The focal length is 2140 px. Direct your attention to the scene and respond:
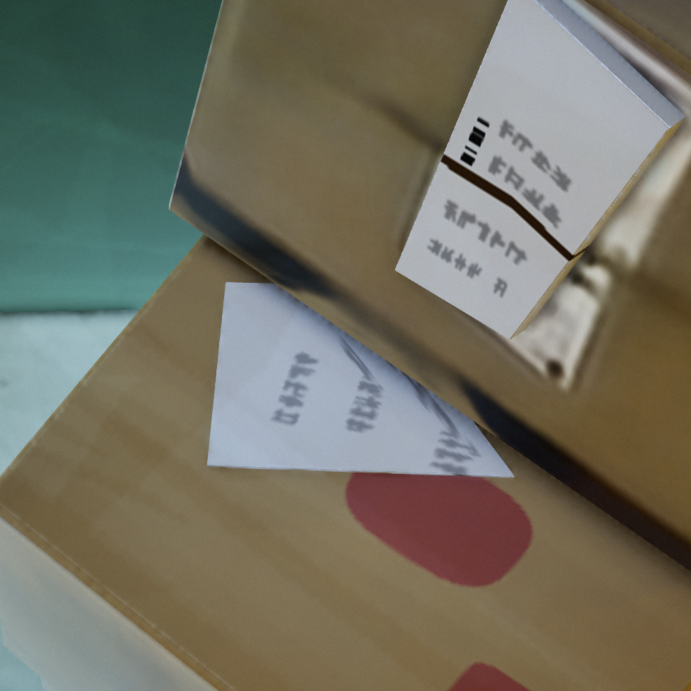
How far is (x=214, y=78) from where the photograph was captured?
0.769 metres

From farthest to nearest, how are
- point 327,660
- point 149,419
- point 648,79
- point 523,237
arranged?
1. point 149,419
2. point 327,660
3. point 523,237
4. point 648,79

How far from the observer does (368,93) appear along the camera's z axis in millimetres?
718

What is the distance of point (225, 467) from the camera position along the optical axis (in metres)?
0.776

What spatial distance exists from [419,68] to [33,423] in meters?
0.808

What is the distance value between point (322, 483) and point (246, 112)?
136mm

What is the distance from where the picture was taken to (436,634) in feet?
2.434

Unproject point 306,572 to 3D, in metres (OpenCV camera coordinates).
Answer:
(-0.014, 0.080, 0.754)

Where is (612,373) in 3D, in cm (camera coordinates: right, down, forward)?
(8.8, 0.9, 70.3)

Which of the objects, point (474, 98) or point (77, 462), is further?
point (77, 462)

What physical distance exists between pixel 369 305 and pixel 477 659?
0.132 m

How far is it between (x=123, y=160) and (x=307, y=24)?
0.639 metres

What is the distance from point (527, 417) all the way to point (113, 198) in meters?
0.688

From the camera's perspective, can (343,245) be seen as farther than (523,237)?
Yes

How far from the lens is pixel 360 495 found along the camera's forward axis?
2.522 ft

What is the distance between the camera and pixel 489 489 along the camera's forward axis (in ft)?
2.522

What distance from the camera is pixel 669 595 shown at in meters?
0.747

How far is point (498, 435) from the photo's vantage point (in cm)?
75.7

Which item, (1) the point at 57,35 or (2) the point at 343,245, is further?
(1) the point at 57,35

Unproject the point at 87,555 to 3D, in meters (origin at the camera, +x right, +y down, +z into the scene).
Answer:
(-0.091, 0.075, 0.760)

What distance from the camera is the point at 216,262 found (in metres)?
0.819

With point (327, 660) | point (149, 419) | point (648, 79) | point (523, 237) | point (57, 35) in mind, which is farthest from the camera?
point (57, 35)
